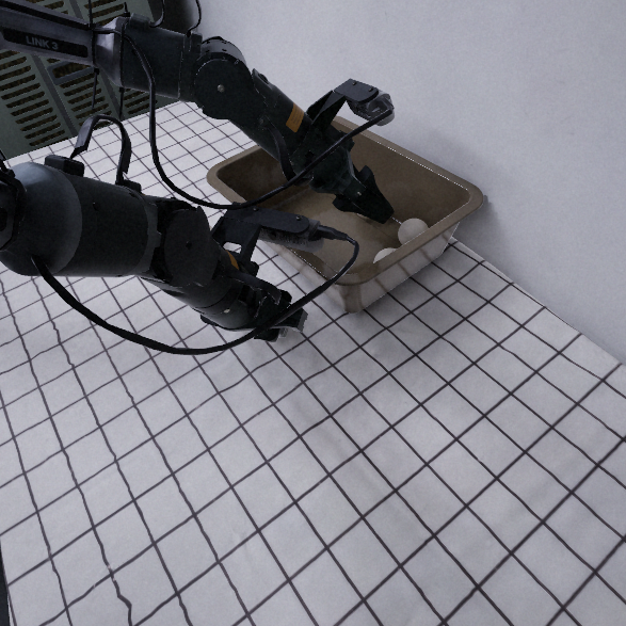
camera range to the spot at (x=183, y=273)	313 mm
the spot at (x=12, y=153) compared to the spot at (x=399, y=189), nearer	the spot at (x=399, y=189)
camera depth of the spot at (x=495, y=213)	546 mm
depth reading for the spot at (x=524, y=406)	460 mm
